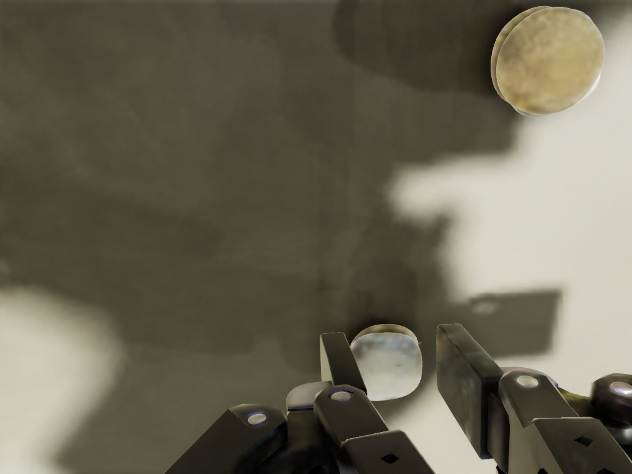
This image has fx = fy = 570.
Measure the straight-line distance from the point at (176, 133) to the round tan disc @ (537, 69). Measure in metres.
Roughly 0.091 metres.

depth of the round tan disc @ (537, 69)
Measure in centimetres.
Roughly 12.7 centimetres.

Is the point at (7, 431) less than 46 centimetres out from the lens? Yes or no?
Yes.

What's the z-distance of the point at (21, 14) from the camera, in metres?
Roughly 0.134 metres.

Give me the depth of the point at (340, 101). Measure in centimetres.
Roughly 15.1 centimetres.

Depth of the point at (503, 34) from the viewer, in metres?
Roughly 0.138 metres.

